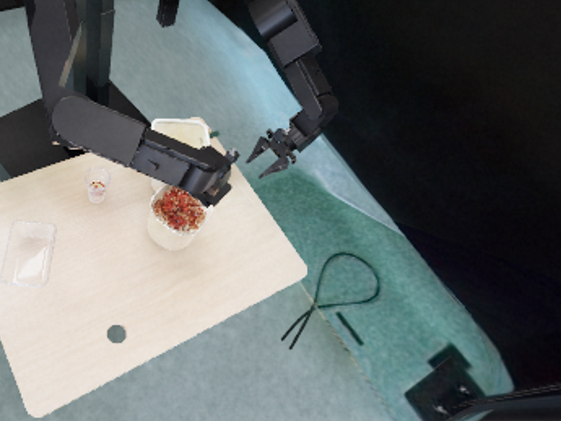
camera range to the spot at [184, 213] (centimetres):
107
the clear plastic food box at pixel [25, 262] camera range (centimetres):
99
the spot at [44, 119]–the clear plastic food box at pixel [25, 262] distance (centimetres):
84
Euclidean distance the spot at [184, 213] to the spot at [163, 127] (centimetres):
28
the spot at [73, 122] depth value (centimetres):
71
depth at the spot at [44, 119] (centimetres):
159
